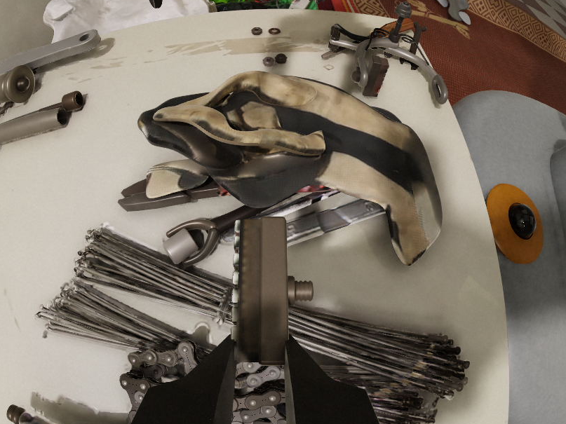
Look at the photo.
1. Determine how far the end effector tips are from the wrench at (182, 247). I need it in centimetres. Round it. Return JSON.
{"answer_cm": 13}
